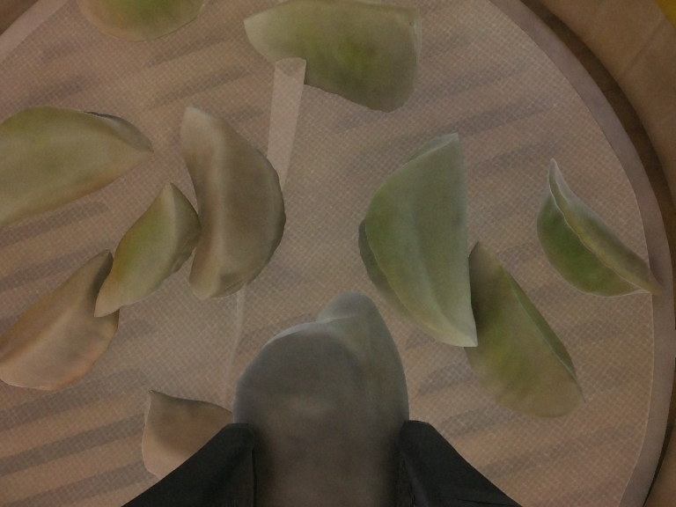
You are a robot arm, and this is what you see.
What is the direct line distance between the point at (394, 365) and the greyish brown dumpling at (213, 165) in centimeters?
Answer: 9.6
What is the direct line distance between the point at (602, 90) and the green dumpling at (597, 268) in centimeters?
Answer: 6.0
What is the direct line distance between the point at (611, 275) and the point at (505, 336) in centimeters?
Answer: 3.1
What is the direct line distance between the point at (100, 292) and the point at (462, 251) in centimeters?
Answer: 10.3
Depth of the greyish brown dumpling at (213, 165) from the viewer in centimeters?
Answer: 18.5
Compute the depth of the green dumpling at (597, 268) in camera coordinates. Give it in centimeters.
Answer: 17.1
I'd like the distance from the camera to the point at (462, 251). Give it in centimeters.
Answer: 17.5
